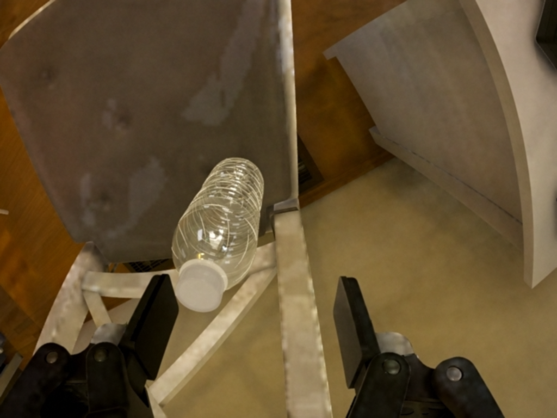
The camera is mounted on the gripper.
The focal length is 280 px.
Along the camera's viewing axis, the clear plastic water bottle at (x=228, y=201) is 20 cm out.
The photo places pixel (x=157, y=7) at a depth of 23 cm.
From the viewpoint of this photo, pixel (x=25, y=37) is 22 cm away.
In this image, the depth of pixel (x=143, y=140) is roughly 30 cm.
The range from the camera to pixel (x=293, y=227) is 33 cm.
In camera coordinates, pixel (x=531, y=268) has a depth of 22 cm.
Ranking pixel (x=395, y=157) and pixel (x=534, y=50) by depth, the farther comes out as pixel (x=395, y=157).
